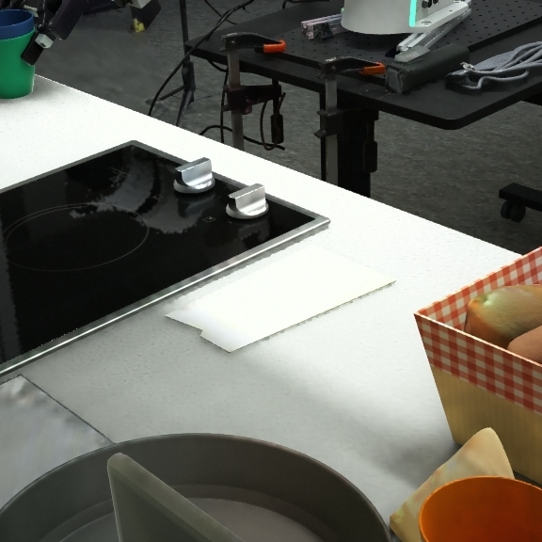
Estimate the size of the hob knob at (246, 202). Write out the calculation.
Real size ~ 3.8 cm
Endpoints: (226, 206), (265, 199)
Size in the image = sqrt((265 - 226)**2 + (206 - 199)**2) = 40 px
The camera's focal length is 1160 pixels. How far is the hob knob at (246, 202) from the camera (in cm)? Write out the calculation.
Depth = focal length * real size / size in the image = 1160 * 3.8 / 40 = 110.2 cm
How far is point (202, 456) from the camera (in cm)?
73.8
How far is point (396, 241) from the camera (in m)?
1.04
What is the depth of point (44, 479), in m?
0.71
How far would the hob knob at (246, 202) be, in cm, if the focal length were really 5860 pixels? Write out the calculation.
Depth = focal length * real size / size in the image = 5860 * 3.8 / 40 = 556.7 cm
